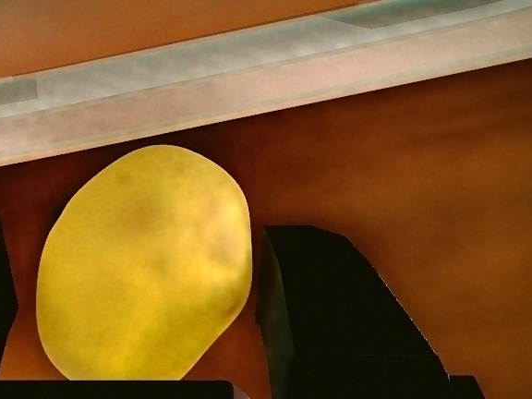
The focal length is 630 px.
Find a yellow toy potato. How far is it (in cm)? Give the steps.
Position in the image: (100, 306)
Edge pixels: (39, 262), (251, 262)
Apparent size = 251 − 39 = 212 px
Real size ≈ 3.6 cm
Distance = focal length × real size ÷ apparent size = 630 × 3.6 ÷ 212 = 10.7 cm
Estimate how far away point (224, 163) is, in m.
0.129
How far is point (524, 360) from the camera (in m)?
0.131
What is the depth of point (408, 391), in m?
0.076
